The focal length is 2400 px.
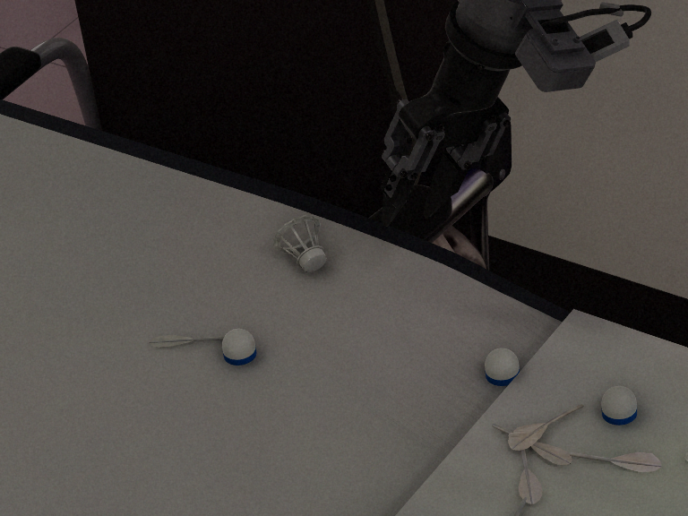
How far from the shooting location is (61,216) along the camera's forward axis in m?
2.085

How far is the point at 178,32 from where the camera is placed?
2.389m

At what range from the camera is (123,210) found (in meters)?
2.082

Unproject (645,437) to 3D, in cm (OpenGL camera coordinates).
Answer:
(22.4, -13.3, -178.0)

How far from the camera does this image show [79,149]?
2.163 meters

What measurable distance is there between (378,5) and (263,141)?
0.861 feet

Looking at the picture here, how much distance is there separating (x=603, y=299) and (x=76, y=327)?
1142 mm

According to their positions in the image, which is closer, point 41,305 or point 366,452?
point 366,452

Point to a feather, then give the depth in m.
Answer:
(527, 485), 1.750 m

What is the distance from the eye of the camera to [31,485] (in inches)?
71.54

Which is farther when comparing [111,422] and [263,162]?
[263,162]

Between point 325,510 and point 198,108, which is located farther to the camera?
point 198,108

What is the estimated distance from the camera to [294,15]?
2.280m

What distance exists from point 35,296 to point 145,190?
16.1 centimetres

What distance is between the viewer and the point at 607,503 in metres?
1.730

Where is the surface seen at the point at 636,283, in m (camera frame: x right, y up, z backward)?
(0.356, -0.031, -2.919)

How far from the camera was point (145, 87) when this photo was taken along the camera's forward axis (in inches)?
97.14

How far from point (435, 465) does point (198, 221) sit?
0.381m
